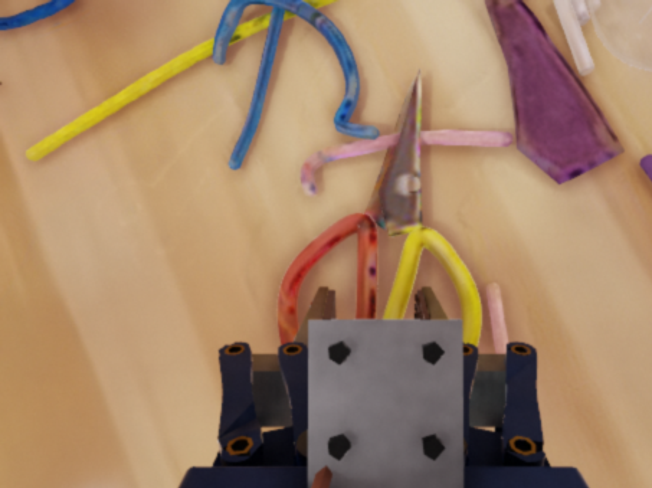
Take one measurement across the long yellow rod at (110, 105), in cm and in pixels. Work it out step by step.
True size ≈ 11.3 cm
Edge pixels: (27, 156), (212, 44)
Size in the image = sqrt((212 - 27)^2 + (156 - 44)^2) = 216 px
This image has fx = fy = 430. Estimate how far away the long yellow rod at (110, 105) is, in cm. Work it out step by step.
Distance = focal length * true size / size in the image = 430 * 11.3 / 216 = 22.5 cm
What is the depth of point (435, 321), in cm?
7.5
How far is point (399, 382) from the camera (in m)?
0.07
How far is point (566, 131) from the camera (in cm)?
21.2
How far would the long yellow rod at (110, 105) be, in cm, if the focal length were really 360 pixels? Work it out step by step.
Distance = focal length * true size / size in the image = 360 * 11.3 / 216 = 18.8 cm
